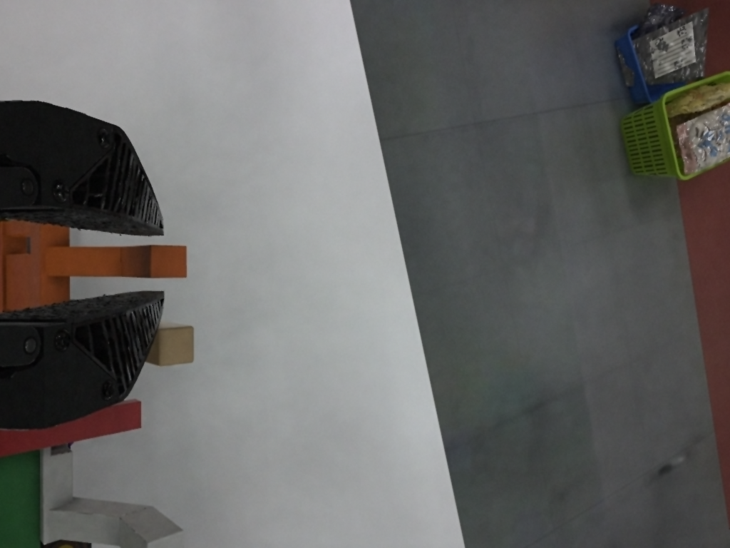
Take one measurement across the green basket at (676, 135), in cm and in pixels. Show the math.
Real size ≈ 25.3 cm
Opposite edges: (670, 91), (699, 173)
Size in pixels = sqrt((699 - 670)^2 + (173 - 91)^2) = 87 px
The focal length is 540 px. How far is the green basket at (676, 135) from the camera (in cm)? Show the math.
Distance from the camera = focal length * real size / size in pixels = 540 * 25.3 / 87 = 157.0 cm
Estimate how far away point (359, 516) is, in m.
0.441
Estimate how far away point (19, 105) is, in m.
0.113
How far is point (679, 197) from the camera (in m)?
1.809
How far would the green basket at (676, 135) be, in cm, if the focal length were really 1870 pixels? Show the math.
Distance from the camera = focal length * real size / size in pixels = 1870 * 25.3 / 87 = 543.8 cm
